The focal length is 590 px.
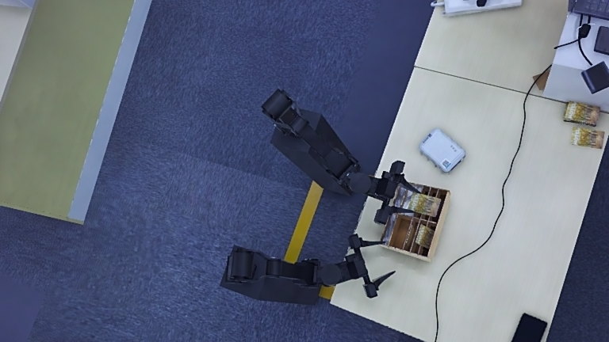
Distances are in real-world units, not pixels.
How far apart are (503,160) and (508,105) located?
0.567ft

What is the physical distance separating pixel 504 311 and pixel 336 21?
66.11 inches

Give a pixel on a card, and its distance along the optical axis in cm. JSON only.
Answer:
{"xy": [417, 205], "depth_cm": 167.0}

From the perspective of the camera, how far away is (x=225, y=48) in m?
2.974

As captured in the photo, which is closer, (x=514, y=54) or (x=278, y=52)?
(x=514, y=54)

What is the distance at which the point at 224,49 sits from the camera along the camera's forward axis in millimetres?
2974

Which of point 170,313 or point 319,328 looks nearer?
point 319,328

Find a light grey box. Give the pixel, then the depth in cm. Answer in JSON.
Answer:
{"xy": [434, 150], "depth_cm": 179.3}

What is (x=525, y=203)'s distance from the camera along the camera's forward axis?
171.0 cm

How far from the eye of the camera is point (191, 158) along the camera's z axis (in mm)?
2876

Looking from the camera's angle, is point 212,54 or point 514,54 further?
point 212,54

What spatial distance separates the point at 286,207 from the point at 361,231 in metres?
0.901

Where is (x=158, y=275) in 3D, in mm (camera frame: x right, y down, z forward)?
(-686, 491, 2774)

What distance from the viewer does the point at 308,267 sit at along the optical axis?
1667 mm

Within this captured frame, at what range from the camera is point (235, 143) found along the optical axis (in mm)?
2832

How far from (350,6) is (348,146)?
705mm

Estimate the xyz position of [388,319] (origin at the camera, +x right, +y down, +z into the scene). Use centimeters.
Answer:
(24.9, 43.8, 173.5)

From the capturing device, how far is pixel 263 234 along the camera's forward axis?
2.681 m

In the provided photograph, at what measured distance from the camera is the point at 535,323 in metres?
1.618
